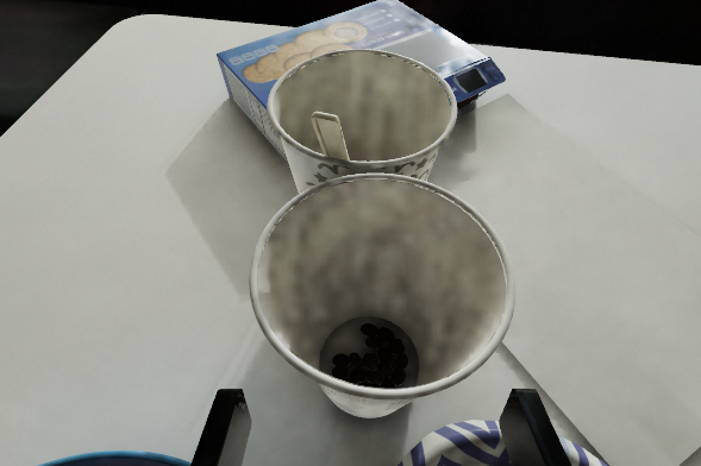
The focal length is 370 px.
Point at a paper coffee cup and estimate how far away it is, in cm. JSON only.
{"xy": [330, 259], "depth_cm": 17.9}
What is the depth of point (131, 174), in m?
0.31
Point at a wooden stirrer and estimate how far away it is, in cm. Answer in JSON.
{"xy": [326, 131], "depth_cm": 12.9}
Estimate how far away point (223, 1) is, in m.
0.91
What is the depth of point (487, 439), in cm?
16.9
